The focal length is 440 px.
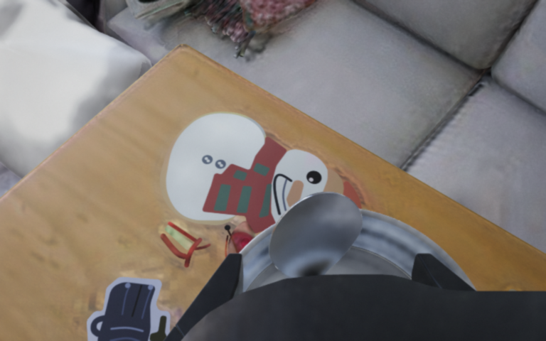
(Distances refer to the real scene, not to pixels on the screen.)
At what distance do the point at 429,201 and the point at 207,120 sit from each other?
0.17 m

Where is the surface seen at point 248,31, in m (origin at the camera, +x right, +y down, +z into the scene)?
(-0.061, -0.345, 1.090)

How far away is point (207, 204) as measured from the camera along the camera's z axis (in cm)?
30.0

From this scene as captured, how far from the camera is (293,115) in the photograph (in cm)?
34.2

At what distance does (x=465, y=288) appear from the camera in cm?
11.3

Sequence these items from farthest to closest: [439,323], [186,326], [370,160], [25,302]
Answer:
[370,160], [25,302], [186,326], [439,323]

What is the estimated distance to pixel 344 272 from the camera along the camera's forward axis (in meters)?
0.20

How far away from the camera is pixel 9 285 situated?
0.27 meters

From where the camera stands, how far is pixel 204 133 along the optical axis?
12.94 inches

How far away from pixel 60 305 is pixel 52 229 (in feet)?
0.17

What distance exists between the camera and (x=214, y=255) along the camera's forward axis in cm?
28.2

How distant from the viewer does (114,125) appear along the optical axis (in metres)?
0.33

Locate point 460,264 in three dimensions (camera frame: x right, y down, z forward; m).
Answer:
(0.123, 0.062, 0.288)

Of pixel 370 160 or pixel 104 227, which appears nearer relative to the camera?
pixel 104 227

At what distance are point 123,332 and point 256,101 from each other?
0.620 ft

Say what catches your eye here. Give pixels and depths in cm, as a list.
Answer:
- spoon [308,233]: 16.6 cm

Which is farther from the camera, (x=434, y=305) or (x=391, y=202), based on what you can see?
(x=391, y=202)

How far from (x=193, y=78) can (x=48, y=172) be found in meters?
0.13
